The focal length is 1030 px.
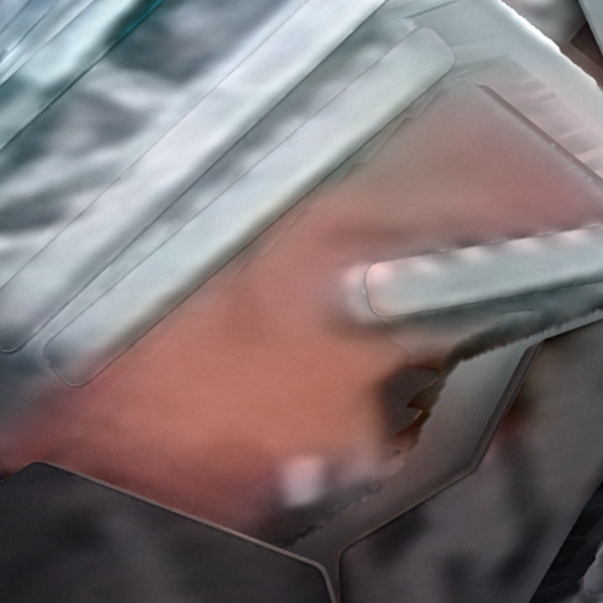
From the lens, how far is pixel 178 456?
19.1 cm

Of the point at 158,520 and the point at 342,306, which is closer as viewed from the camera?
the point at 158,520

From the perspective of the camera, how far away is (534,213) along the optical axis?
0.665 ft

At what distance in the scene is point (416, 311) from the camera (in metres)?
0.195

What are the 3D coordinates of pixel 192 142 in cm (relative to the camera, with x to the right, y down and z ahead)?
(-2.1, -3.0, 19.9)

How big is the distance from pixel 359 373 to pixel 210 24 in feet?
0.246

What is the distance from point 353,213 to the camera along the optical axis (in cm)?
20.1

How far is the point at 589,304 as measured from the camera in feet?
0.655

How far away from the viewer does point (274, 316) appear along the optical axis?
19.6cm

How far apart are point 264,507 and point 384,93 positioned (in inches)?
3.29

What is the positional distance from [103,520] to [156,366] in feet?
0.110

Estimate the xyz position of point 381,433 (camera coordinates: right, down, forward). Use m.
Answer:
(0.015, 0.025, 0.194)

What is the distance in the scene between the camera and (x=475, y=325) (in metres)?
0.195

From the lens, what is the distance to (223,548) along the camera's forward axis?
169mm

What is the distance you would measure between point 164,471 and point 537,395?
0.230 feet

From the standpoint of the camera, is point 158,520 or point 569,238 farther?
point 569,238
